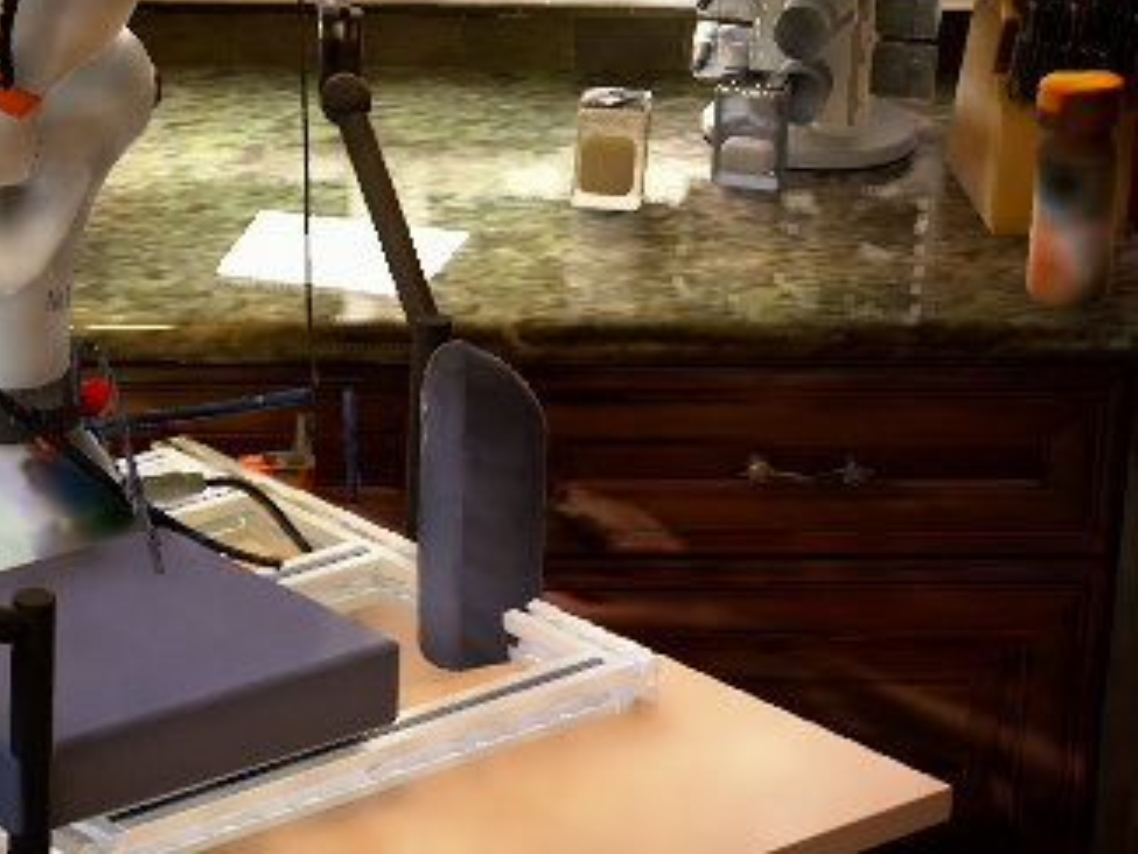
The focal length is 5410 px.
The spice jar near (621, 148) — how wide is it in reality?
0.06 m
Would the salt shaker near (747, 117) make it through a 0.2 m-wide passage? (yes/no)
yes
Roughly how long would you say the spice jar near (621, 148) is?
0.10 m
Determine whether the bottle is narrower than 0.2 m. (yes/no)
yes
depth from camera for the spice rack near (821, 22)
4.47 m
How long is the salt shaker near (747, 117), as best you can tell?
0.10 m
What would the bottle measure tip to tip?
0.19 m
